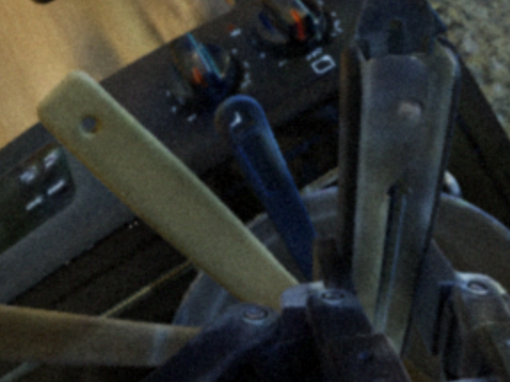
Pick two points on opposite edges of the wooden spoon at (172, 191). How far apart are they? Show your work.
Physical size ~ 2.6 cm
Edge pixels: (144, 221), (191, 172)
Size in the image = sqrt((191 - 144)**2 + (221 - 172)**2) = 68 px
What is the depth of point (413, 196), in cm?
13.4
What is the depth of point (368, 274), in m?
0.150
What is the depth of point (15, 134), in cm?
126.2
